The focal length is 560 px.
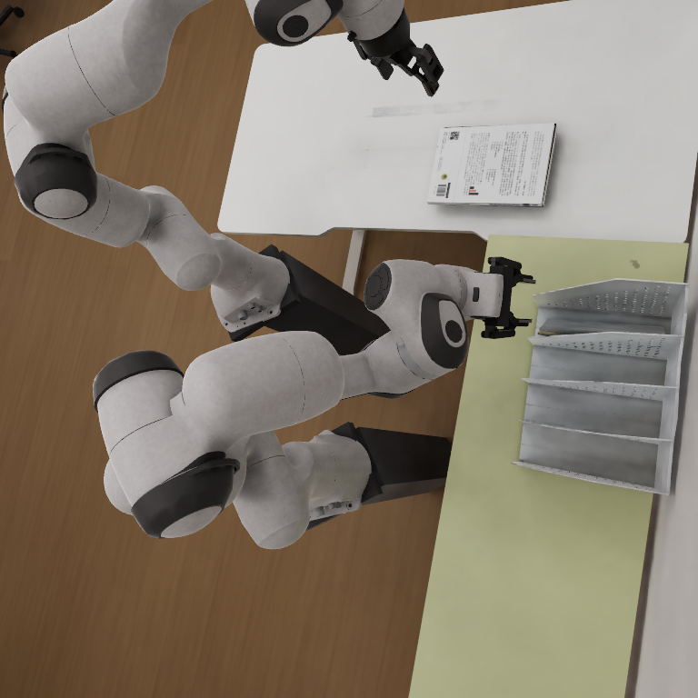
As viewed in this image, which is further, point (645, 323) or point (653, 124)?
point (653, 124)

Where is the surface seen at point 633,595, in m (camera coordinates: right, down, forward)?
(0.527, 0.458, 1.041)

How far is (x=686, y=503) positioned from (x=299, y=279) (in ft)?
3.233

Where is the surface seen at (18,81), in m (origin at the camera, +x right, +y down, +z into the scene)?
(-0.400, -0.324, 0.679)

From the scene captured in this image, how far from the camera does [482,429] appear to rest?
120.3 centimetres

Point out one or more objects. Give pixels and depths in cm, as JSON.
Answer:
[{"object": "white book", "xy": [496, 174], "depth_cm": 124.2}, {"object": "desk file rack", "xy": [604, 373], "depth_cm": 111.4}]

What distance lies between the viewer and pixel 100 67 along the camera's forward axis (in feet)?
2.204

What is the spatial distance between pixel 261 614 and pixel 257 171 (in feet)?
5.269

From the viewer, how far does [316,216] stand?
148.5 cm

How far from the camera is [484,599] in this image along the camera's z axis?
114.7cm

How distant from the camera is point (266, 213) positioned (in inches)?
61.28

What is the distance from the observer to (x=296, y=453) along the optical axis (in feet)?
3.366

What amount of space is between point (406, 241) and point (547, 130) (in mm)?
961

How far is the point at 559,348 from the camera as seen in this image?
1.157 metres

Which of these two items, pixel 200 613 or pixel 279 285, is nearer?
pixel 279 285

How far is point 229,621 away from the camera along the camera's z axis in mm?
2179

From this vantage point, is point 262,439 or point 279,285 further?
point 279,285

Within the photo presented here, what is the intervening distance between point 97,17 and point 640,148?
104.1 centimetres
